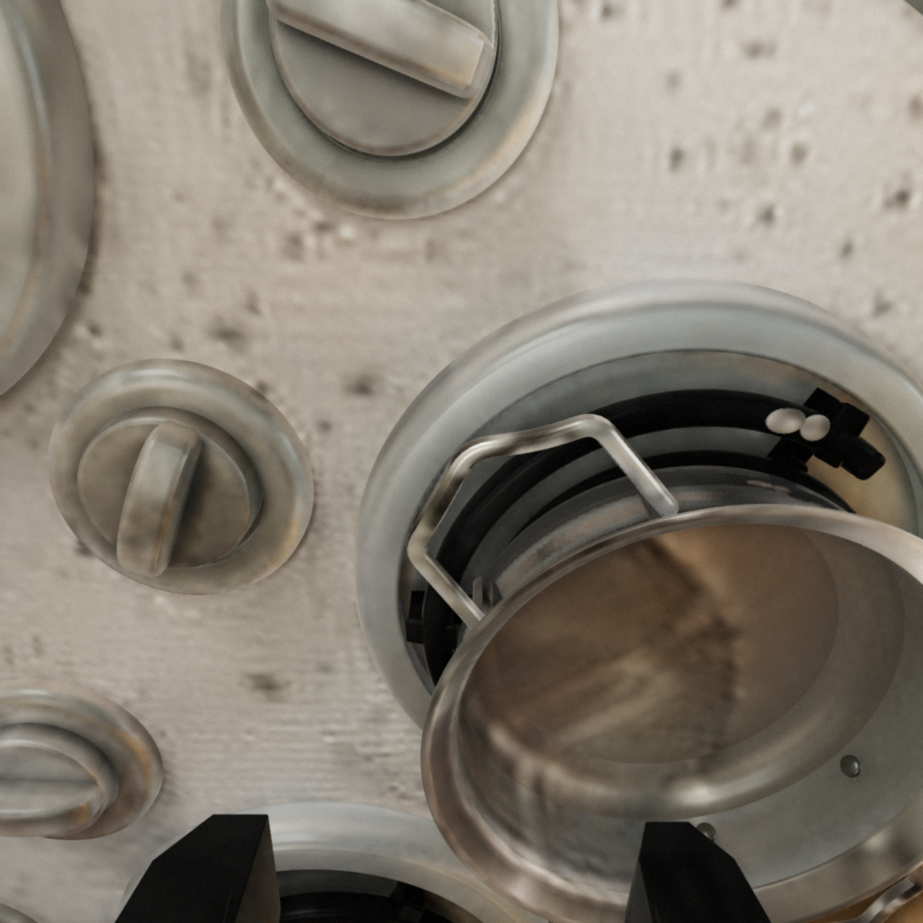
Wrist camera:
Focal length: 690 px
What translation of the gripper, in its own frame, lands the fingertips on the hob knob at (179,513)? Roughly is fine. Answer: 5 cm to the left, 3 cm up, 5 cm forward
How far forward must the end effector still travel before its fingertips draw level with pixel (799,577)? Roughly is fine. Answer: roughly 5 cm
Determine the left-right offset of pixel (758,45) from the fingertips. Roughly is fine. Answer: 5 cm to the right
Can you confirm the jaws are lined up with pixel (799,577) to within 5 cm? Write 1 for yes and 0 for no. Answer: 0
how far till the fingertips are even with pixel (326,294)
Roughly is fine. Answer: roughly 7 cm
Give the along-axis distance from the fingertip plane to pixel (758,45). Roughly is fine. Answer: roughly 7 cm
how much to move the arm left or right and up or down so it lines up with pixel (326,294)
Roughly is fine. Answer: 2 cm to the left, 7 cm up
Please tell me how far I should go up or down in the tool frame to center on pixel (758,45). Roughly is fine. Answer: 11 cm up
